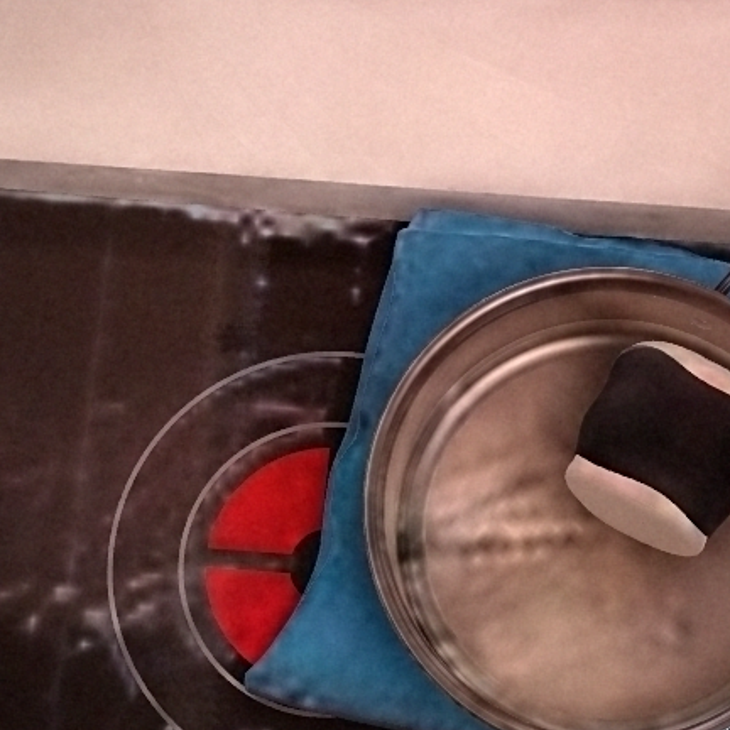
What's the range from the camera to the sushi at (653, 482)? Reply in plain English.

In this image, the depth of the sushi at (653, 482) is roughly 658 millimeters.

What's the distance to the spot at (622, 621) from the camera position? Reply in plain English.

The range from the camera to the spot at (622, 621) is 681 millimeters.

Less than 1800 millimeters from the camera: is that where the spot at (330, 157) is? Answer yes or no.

Yes

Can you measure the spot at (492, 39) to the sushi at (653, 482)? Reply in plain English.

From the spot at (492, 39) to the sushi at (653, 482) it is 117 millimeters.

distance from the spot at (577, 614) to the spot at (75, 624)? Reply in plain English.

Going straight from the spot at (577, 614) to the spot at (75, 624) covers 103 millimeters.

